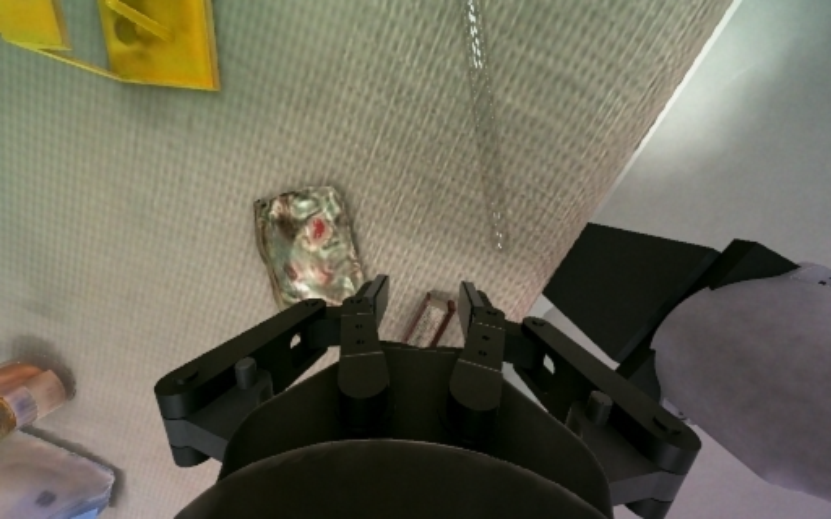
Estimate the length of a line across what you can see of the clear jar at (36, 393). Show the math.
Actual size ~ 7.9 cm
Endpoints: (21, 355), (46, 415)
Size in pixels = sqrt((46 - 21)**2 + (415 - 355)**2) = 65 px
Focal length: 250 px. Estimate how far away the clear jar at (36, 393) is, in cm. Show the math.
Depth = focal length * actual size / size in pixels = 250 * 7.9 / 65 = 30.4 cm
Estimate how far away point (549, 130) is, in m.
0.208
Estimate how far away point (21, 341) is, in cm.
30.6
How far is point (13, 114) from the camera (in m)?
0.232
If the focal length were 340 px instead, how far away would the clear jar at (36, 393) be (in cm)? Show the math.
Depth = focal length * actual size / size in pixels = 340 * 7.9 / 65 = 41.3 cm
